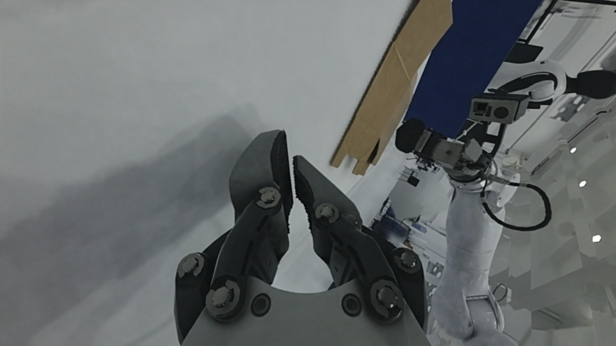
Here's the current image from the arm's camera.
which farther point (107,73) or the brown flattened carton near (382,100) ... the brown flattened carton near (382,100)
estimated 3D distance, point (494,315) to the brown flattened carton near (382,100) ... 55 cm
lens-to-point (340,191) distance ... 10 cm
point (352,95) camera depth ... 20 cm
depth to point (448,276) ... 50 cm
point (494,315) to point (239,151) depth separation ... 34 cm
